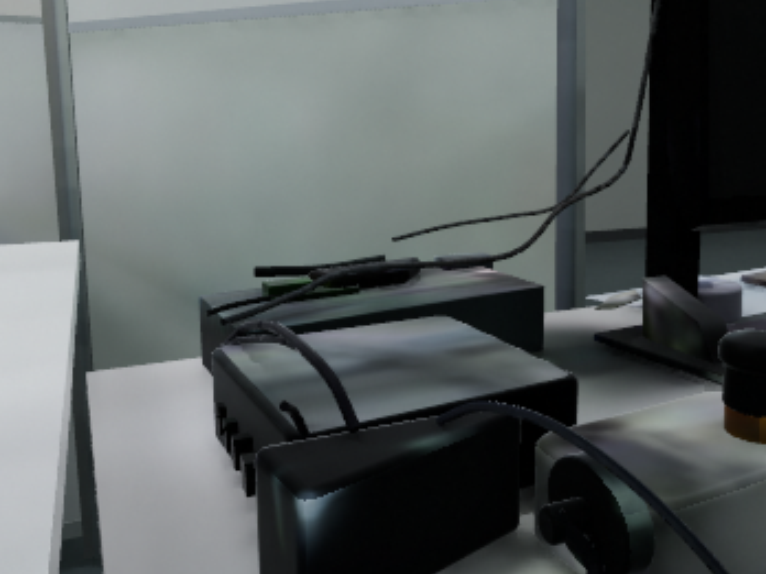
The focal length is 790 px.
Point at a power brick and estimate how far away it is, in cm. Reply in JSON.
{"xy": [410, 502], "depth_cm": 28.9}
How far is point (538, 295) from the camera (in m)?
0.58
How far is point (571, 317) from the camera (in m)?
0.69
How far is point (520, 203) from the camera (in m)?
1.00
